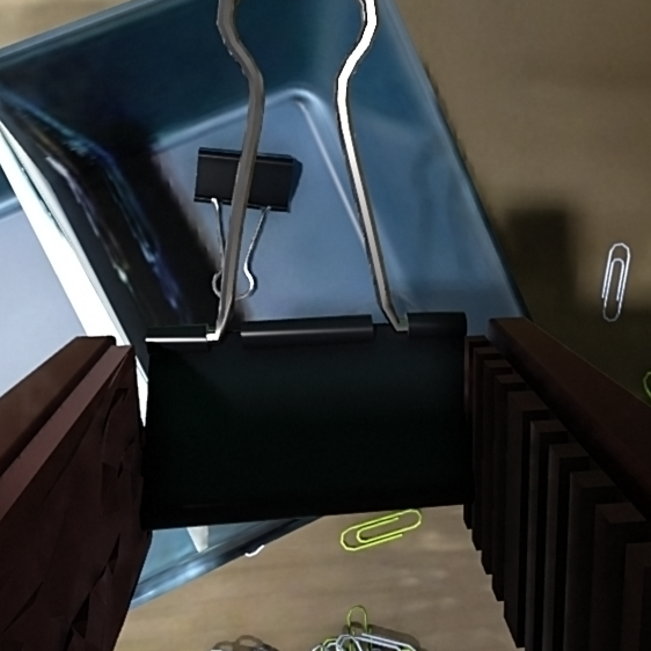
Estimate the distance between the camera and point x=276, y=364. (Unit: cm) Number only.
=> 7.8
Estimate the distance between the camera and point x=485, y=287. (Unit: cm) Number only.
=> 20.5
Estimate the distance between the camera and point x=345, y=221. (Unit: cm) Number only.
=> 27.9
Estimate the distance between the camera and the binder clip at x=346, y=414. (Unit: cm) Number only.
=> 7.6
Estimate the distance between the camera and point x=20, y=211. (Unit: cm) Number only.
=> 26.7
